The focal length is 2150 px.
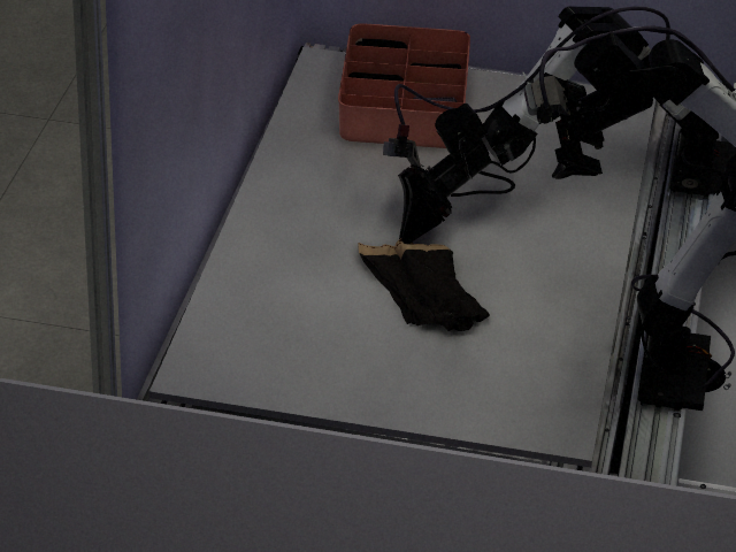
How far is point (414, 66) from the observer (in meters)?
4.073

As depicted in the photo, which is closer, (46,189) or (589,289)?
(589,289)

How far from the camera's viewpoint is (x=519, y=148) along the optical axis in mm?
3685

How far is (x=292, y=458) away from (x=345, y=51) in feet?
7.929

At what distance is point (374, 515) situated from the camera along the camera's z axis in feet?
6.403

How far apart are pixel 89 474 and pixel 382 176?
1.952 meters

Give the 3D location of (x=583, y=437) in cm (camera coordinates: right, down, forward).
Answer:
(33.4, 25.0, 332.7)

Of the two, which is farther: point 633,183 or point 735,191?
point 633,183

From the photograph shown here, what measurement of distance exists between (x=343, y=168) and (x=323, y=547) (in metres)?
1.969

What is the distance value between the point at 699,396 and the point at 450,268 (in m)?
0.501

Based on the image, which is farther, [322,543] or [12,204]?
[12,204]

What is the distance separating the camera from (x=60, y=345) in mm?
4677

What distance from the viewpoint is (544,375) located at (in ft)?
11.306

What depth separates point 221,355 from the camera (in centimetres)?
345.6

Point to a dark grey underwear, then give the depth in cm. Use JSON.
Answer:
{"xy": [418, 271], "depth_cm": 360.7}

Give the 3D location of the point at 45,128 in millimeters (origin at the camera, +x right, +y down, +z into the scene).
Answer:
(-807, -370, 5373)

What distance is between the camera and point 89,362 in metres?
4.633

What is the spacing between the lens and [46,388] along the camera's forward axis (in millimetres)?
1942
